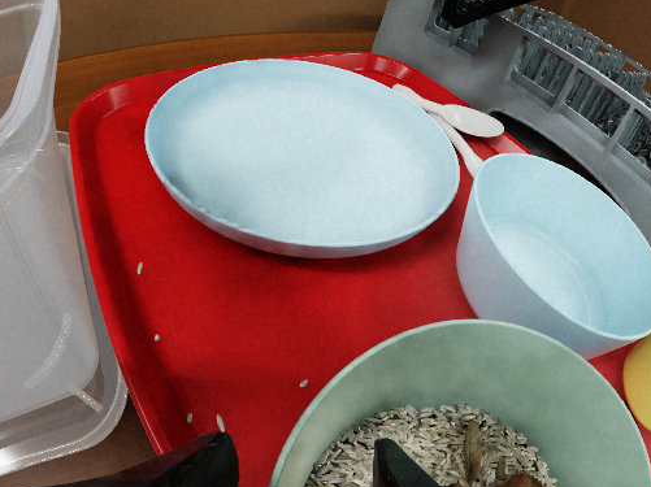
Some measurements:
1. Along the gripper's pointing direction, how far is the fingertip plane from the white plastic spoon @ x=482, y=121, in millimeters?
~236 mm.
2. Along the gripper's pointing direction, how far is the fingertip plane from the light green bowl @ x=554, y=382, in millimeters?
~39 mm.
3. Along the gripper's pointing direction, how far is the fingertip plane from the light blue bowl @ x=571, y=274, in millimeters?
~131 mm.
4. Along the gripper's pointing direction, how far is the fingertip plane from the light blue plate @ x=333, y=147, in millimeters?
~174 mm.
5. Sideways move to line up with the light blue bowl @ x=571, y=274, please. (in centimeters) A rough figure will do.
15 cm to the right.
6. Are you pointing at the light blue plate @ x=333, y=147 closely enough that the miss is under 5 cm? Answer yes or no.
No.
